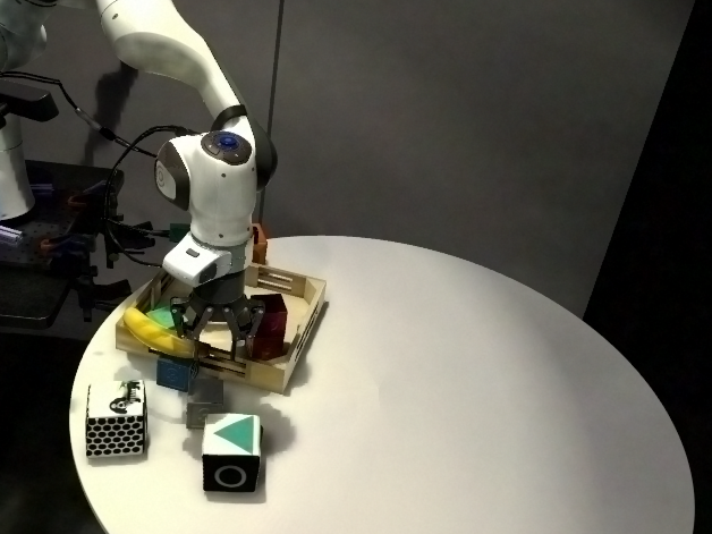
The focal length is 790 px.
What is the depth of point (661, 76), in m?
2.082
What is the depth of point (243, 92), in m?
2.312
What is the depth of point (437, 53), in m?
2.160
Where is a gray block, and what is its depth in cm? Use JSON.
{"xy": [198, 389], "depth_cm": 120.0}
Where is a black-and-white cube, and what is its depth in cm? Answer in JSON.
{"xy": [238, 438], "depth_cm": 108.9}
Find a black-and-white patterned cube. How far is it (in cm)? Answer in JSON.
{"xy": [120, 432], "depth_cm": 111.1}
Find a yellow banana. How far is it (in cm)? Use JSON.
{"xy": [146, 328], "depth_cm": 125.7}
